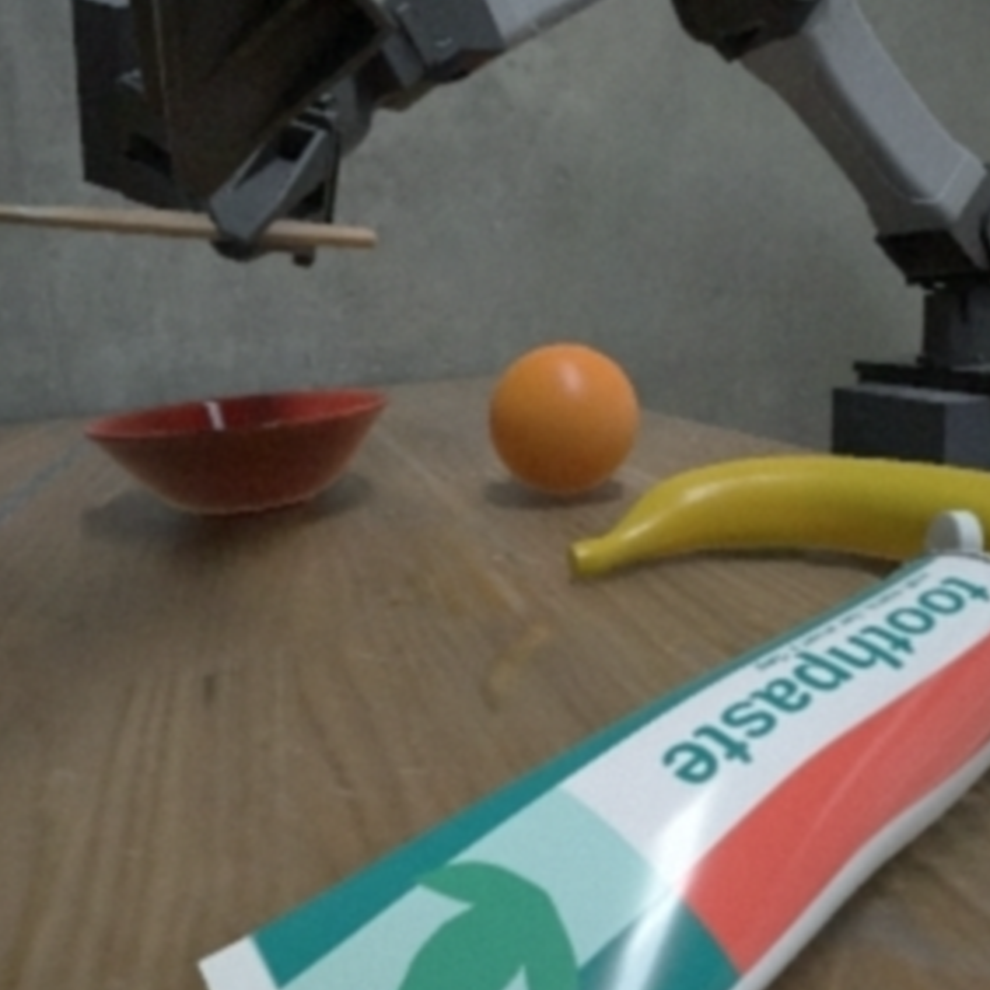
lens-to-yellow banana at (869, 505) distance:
283 millimeters
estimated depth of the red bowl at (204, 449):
397 millimeters
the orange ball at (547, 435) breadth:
72 millimeters
